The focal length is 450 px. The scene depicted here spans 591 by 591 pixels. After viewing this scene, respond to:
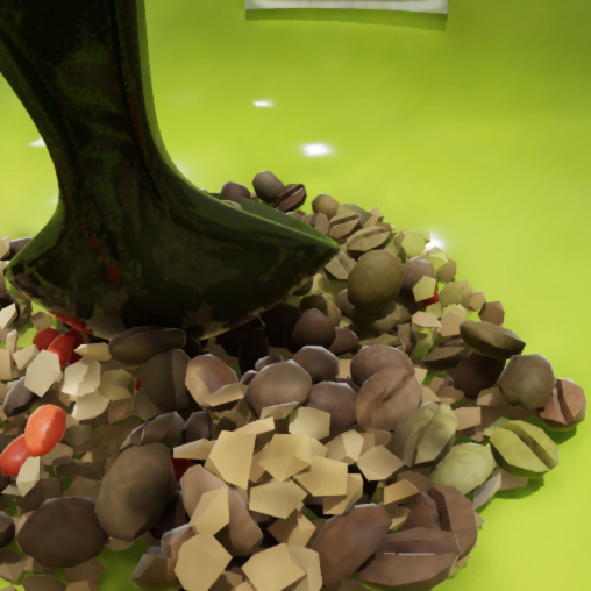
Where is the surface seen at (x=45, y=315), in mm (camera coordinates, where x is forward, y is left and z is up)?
(88, 54, -3)

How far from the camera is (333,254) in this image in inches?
2.68

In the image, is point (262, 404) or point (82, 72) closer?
point (82, 72)

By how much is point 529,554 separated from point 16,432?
0.073m

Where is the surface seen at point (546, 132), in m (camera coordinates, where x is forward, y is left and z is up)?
(0.091, -0.059, 0.040)

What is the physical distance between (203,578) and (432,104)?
0.400ft

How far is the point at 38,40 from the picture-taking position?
0.094 feet

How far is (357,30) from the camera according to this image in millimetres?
119

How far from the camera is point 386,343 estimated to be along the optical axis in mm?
71

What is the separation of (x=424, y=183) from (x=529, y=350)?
5.7 centimetres

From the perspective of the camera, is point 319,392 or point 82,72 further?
point 319,392

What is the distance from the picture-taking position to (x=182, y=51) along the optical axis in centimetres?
12.5

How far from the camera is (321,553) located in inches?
1.40

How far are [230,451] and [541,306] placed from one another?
6.4cm

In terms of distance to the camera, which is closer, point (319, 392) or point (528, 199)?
point (319, 392)

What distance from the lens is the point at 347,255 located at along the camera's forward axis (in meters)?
0.098

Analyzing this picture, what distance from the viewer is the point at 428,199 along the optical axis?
0.110 meters
